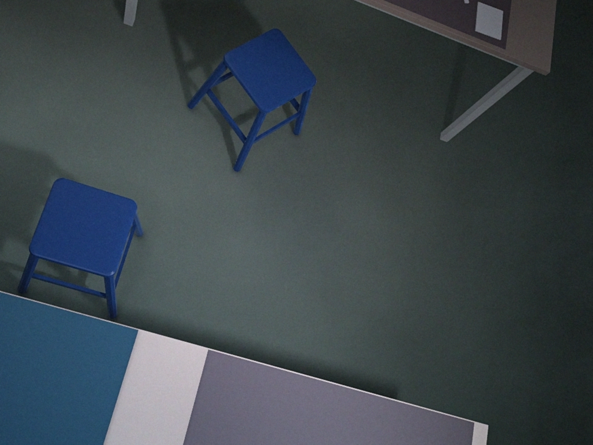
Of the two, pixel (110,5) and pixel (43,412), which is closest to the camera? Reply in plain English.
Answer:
Pixel (43,412) sits closer.
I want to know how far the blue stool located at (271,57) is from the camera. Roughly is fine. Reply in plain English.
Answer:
Roughly 9 feet.
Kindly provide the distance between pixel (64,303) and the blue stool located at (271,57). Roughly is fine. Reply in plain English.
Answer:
About 4 feet.
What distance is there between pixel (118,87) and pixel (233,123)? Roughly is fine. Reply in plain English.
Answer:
About 2 feet apart.
